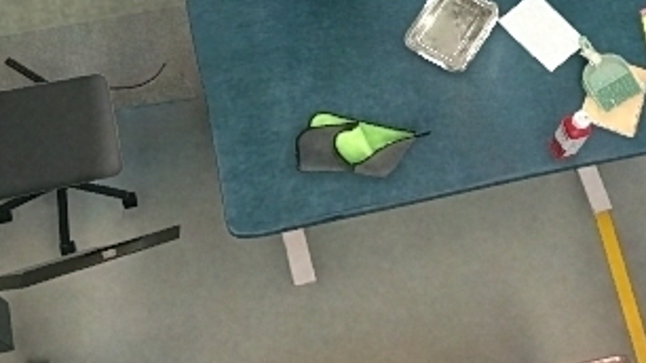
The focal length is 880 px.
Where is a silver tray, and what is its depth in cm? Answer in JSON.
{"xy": [459, 34], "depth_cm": 240.2}
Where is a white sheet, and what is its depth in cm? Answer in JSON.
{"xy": [549, 45], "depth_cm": 242.1}
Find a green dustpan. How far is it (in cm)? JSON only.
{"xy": [602, 81], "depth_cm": 234.9}
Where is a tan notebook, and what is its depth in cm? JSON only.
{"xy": [613, 119], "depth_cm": 233.7}
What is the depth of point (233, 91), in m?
2.265
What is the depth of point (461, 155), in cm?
226.4
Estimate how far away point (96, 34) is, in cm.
312.8
